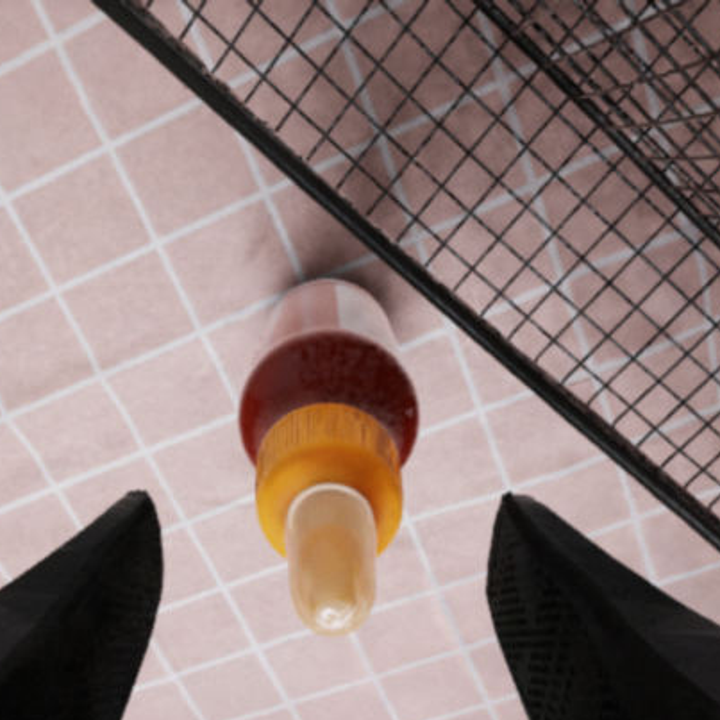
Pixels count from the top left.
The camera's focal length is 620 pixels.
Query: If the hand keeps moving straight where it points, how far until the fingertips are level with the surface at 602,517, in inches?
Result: 5.6 inches
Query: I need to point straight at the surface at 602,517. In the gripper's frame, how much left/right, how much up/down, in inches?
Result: right: 5.1 inches and down: 3.5 inches
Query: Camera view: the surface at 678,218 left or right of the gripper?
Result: right
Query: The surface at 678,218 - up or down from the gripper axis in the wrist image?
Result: up
